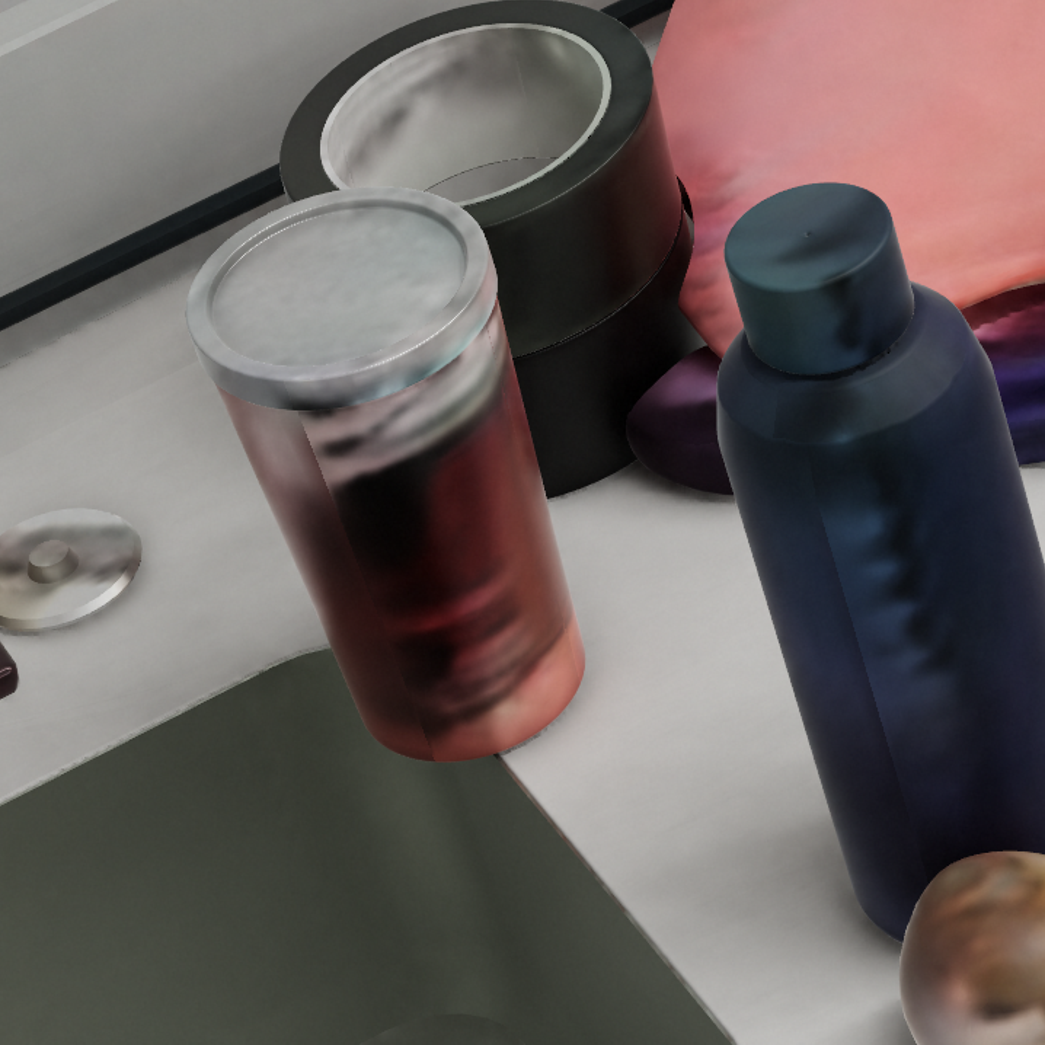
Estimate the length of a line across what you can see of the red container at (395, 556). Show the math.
Physical size ≈ 7.1 cm
Opposite edges: (304, 585), (548, 509)
Apparent size = √((548 − 304)² + (585 − 509)²) = 256 px
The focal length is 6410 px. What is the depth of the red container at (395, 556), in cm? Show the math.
Depth = focal length × physical size ÷ apparent size = 6410 × 7.1 ÷ 256 = 177.8 cm
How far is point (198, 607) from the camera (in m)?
1.90
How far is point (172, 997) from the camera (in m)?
1.91
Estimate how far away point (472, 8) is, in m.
1.93
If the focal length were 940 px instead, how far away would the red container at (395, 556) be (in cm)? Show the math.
Depth = focal length × physical size ÷ apparent size = 940 × 7.1 ÷ 256 = 26.1 cm
